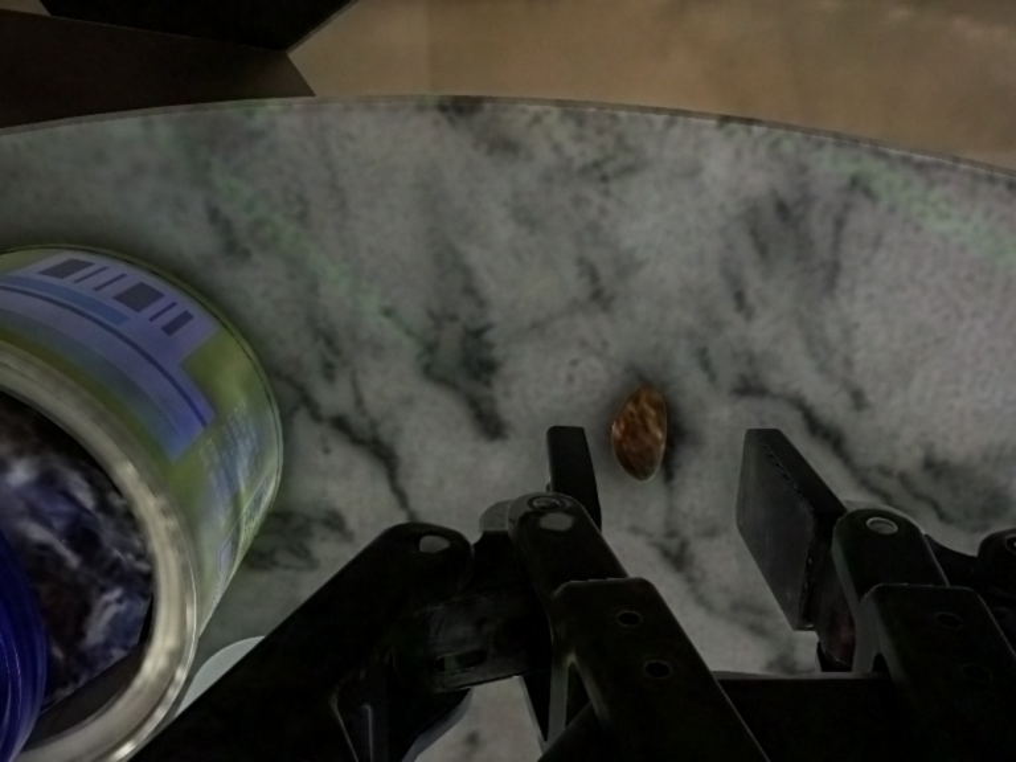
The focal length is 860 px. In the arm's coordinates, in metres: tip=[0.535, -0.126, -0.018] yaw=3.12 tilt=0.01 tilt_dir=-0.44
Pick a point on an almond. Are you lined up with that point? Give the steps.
Almond: at (631, 425)
Spot straight below the gripper: (648, 449)
Offset right in the picture ~ -0.004 m
Offset up in the picture ~ 0.005 m
Picture right, in the arm's axes = (cos(yaw), sin(yaw)) = (cos(3.12), sin(3.12)) = (-1.000, 0.022)
Picture up, in the arm's axes = (-sin(yaw), cos(yaw)) = (-0.022, -1.000)
Move = offset right * picture right + offset up * picture up = -0.004 * (-1.000, 0.022) + 0.005 * (-0.022, -1.000) = (0.004, -0.005) m
Target = tip + move = (0.535, -0.126) + (0.004, -0.005) = (0.539, -0.131) m
Distance to move = sqrt(0.004**2 + (-0.005)**2) = 0.006 m
Lined up (within 0.02 m)? 0.006 < 0.02, so yes
